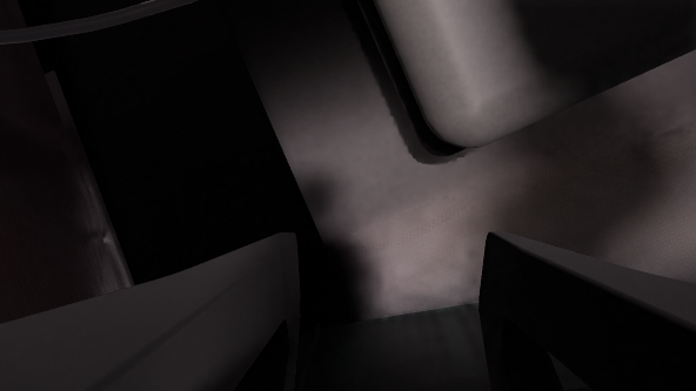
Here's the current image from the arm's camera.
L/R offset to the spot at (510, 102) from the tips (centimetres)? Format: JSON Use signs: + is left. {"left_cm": -10.7}
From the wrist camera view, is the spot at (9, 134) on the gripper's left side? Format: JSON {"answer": true}
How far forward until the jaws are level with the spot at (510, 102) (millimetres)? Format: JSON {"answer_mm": 347}
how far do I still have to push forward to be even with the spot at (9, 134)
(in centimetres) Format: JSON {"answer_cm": 33.7}
